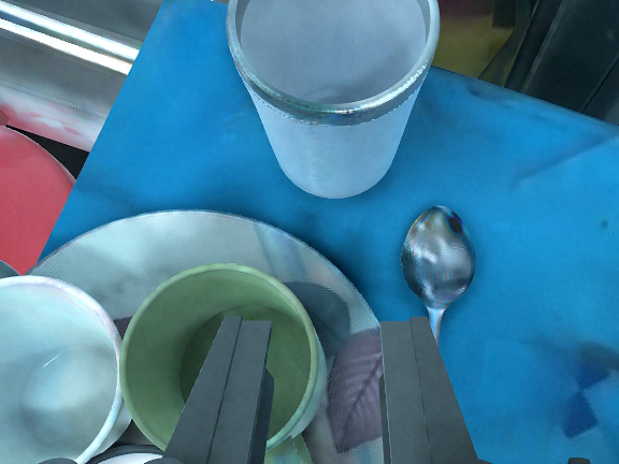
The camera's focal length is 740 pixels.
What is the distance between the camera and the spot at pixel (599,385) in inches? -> Around 15.2 inches
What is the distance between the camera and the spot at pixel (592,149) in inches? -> Around 16.7 inches
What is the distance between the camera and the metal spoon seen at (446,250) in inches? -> Around 16.1 inches
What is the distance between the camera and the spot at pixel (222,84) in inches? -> Around 17.5 inches
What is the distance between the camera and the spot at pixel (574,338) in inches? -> Around 15.5 inches
